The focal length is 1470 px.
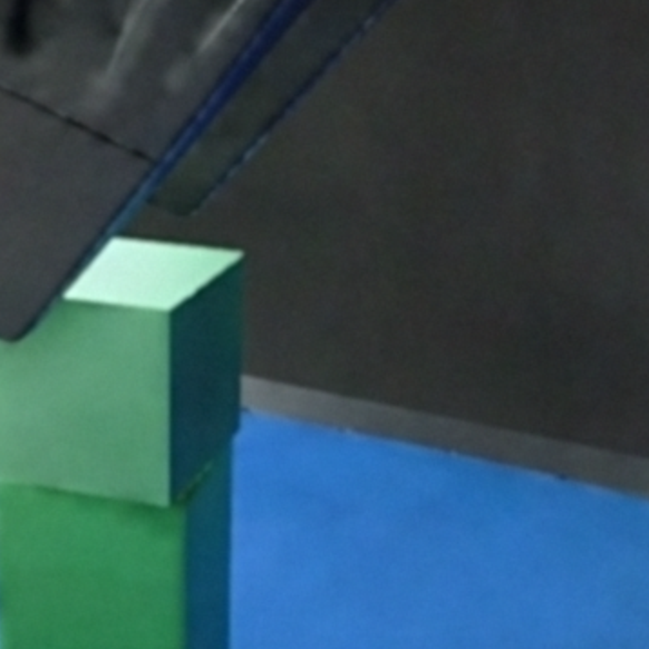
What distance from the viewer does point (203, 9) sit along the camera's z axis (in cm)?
13.5

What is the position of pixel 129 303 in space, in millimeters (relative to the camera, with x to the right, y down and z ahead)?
(-24, -3, 183)

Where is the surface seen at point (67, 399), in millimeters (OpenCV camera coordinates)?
(-33, 10, 190)

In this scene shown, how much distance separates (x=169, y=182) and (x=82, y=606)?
64 millimetres

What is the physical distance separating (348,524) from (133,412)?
134mm

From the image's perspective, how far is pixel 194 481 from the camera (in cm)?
19.9

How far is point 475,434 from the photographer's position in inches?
14.40

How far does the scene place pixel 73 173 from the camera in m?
0.15

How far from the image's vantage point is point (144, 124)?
0.14 m

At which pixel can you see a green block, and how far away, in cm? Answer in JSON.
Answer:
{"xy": [118, 599], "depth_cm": 19.8}

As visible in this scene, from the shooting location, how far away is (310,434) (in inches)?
14.21

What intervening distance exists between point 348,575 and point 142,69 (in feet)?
0.56

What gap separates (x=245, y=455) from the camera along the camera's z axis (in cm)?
34.9

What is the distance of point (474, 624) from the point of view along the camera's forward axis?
27.4 centimetres

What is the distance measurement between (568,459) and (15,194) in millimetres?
220
